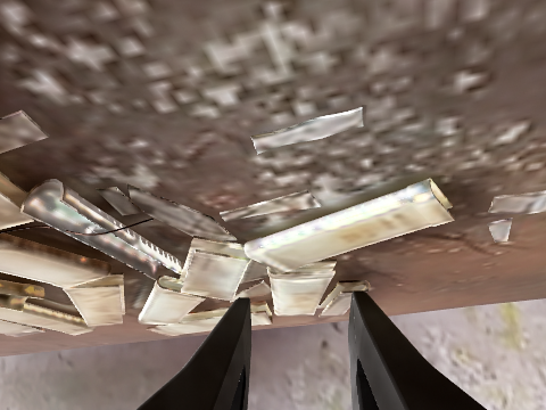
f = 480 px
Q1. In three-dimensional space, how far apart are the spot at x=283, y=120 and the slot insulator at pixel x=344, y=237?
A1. roughly 1.3 inches

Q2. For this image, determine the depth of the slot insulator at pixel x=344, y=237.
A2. roughly 3.5 inches

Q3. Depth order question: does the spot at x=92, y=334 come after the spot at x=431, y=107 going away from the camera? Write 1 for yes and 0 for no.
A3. 1

